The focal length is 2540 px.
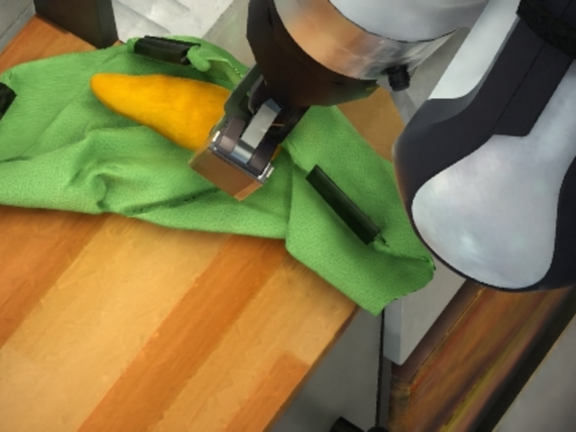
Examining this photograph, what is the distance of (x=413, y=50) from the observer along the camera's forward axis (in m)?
1.117

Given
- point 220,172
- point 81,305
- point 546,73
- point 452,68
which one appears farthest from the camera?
point 81,305

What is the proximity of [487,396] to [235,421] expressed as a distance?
0.572m

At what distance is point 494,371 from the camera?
1793 millimetres

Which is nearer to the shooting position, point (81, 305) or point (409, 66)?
point (409, 66)

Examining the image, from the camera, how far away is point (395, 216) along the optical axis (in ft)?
4.298

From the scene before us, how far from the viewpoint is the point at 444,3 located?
3.502ft

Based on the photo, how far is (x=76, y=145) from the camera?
131.5cm

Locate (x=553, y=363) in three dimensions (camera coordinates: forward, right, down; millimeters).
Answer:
(1930, 202, 112)

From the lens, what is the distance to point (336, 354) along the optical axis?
54.08 inches

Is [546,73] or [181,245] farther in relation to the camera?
[181,245]

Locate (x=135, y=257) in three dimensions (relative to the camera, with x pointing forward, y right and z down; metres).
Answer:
(1.319, -0.079, 0.021)

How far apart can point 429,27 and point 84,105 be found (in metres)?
0.309

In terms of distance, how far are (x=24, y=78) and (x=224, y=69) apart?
0.125 meters

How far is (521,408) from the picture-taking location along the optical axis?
1912 mm

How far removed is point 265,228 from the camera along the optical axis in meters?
1.313

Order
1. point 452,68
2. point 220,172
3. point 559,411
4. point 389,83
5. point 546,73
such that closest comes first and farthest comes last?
point 546,73 → point 452,68 → point 389,83 → point 220,172 → point 559,411

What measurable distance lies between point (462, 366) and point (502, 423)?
0.291m

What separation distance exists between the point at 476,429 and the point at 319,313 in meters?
0.572

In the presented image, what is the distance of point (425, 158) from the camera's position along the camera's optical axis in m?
1.011

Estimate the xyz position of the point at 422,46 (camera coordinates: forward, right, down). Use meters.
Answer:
(1.116, 0.059, -0.074)

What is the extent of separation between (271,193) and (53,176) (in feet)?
0.376
